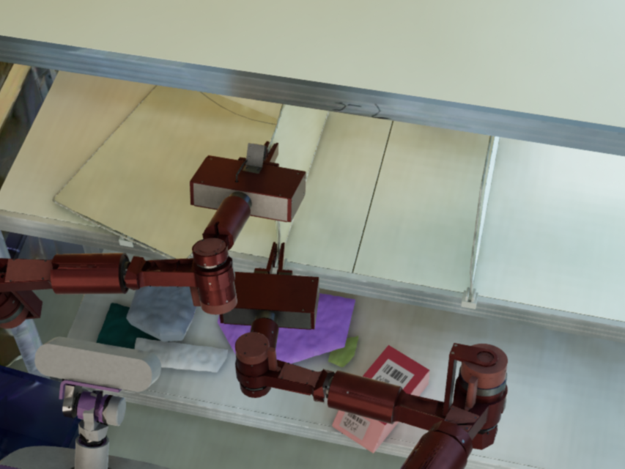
Of pixel column 244, row 169 and the small green flat scrap @ column 349, row 347, which is a longer way from the camera? Reply in plain English. Answer: That would be the small green flat scrap @ column 349, row 347.
Of the white flat packet @ column 211, row 363 and pixel column 58, row 289, which is a longer way from the camera? Reply in plain English. Answer: That would be the white flat packet @ column 211, row 363.
Of pixel column 370, row 448 and pixel column 103, row 418, which is a longer way from the camera? Reply in plain English. Answer: That would be pixel column 370, row 448.
Depth of pixel column 197, row 281 from the viewer? Reply in plain English. Answer: Around 5.9 ft.
Estimate the distance from the camera to pixel column 319, row 379. Reply in plain English. Answer: It's about 6.4 ft away.
Please tell me the depth of pixel column 264, row 173 as seen from the camera. Reply in plain English. Answer: Maybe 6.4 ft.
From the small green flat scrap @ column 349, row 347, how far is the white flat packet @ column 211, row 363? Reply in plain English. Answer: Approximately 1.0 ft.
What's the length of the vector from pixel column 370, row 448 to pixel column 319, row 379? Reply in plain English. Answer: approx 2.5 ft
